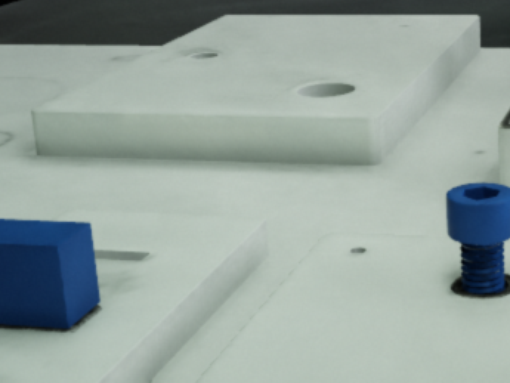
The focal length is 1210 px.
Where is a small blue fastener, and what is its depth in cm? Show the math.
Location: (472, 216)
Edge pixels: (481, 183), (481, 293)
Span in the image = 293 − 183 = 110 px
Real span ≈ 2.0 cm
Depth = focal length × real span ÷ span in the image = 1210 × 2.0 ÷ 110 = 22.0 cm
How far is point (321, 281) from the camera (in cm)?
23.2
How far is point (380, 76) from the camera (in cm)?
37.5
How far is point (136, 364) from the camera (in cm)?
20.9
